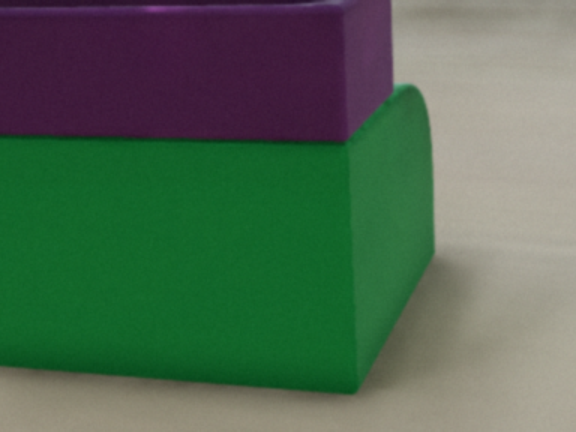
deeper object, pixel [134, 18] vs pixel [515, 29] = pixel [515, 29]
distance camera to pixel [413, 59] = 17.0 inches
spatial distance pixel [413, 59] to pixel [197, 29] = 10.1 inches
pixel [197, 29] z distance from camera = 7.2 inches
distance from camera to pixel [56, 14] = 7.4 inches
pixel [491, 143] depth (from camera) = 12.8 inches
